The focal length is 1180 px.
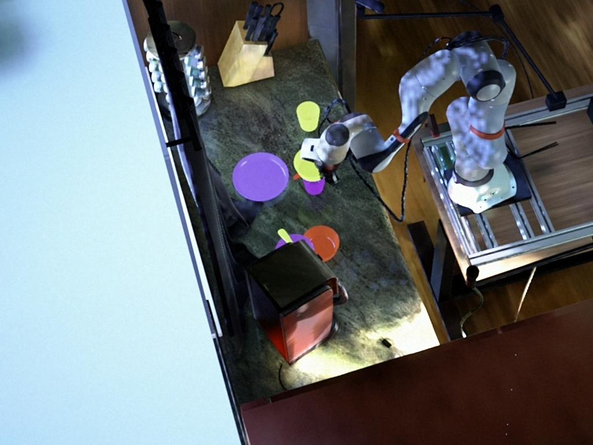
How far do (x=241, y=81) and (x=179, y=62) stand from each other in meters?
1.418

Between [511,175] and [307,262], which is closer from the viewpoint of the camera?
[307,262]

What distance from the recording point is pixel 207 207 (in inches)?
114.12

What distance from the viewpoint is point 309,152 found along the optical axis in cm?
351.2

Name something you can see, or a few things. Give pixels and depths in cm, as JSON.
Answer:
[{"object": "coffee maker", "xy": [300, 295], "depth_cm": 327.5}, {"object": "wooden knife block", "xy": [237, 60], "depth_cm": 395.9}, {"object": "yellow cup", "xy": [309, 110], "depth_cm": 397.1}, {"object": "purple plate", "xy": [250, 180], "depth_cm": 389.0}]

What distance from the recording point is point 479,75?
326.1cm

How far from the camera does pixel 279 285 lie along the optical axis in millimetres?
3290

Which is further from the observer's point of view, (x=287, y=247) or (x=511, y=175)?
(x=511, y=175)

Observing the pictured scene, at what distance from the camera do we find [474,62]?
10.771 feet

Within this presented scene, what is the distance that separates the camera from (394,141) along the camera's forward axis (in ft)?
11.093

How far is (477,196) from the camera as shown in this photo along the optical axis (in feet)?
12.529

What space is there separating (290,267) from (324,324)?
0.845 feet

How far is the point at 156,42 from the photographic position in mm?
2645

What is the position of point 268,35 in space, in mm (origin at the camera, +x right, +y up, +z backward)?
(-93, 621, -3916)

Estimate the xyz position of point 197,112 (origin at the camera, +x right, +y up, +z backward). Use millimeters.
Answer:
(-337, 374, -4014)

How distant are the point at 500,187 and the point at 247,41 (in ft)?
3.160

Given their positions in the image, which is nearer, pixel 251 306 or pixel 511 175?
pixel 251 306

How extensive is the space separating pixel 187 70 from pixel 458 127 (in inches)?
35.79
